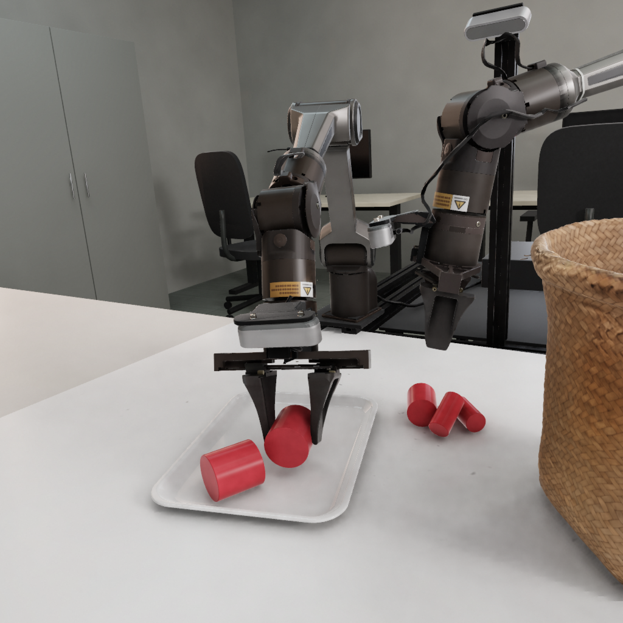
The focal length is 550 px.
Q: how far the red cylinder located at (x=421, y=396) from the spot at (x=563, y=488)
Use inches. Roughly is fine. Reply in plain English.
A: The actual distance between the red cylinder located at (x=421, y=396) and the spot at (x=563, y=488) is close to 9in.
Q: Report the point-to-point distance between the spot at (x=239, y=445) and the spot at (x=548, y=575). Use inches. Roughly is fine. Reply in plain English.
A: The straight-line distance between the spot at (x=239, y=445) and the spot at (x=548, y=575) is 11in.
Q: Which one is farther, camera-wise: the red cylinder located at (x=421, y=396) or the spot at (x=367, y=526)? Reply in plain English.
A: Measured from the camera, the farther of the red cylinder located at (x=421, y=396) and the spot at (x=367, y=526) is the red cylinder located at (x=421, y=396).
Q: What's the range from the camera to the spot at (x=239, y=445), in inches? Roughly is fine. Reply in plain English.
A: Measured from the camera, the spot at (x=239, y=445) is 21in away.
